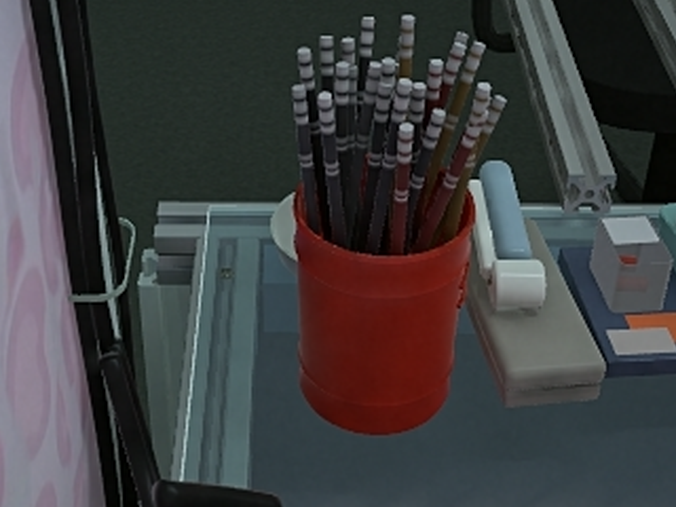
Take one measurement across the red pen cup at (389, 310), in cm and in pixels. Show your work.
Physical span ~ 7.9 cm
Edge pixels: (298, 307), (458, 313)
Span in pixels = sqrt((458 - 298)**2 + (313 - 307)**2) = 160 px
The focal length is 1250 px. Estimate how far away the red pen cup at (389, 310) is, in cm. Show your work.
Distance from the camera = focal length * physical span / span in pixels = 1250 * 7.9 / 160 = 61.7 cm
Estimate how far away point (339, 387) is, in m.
0.627
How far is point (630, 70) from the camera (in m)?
1.518
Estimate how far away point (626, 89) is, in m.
1.482
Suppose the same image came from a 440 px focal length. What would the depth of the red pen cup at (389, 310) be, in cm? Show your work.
Distance from the camera = focal length * physical span / span in pixels = 440 * 7.9 / 160 = 21.7 cm
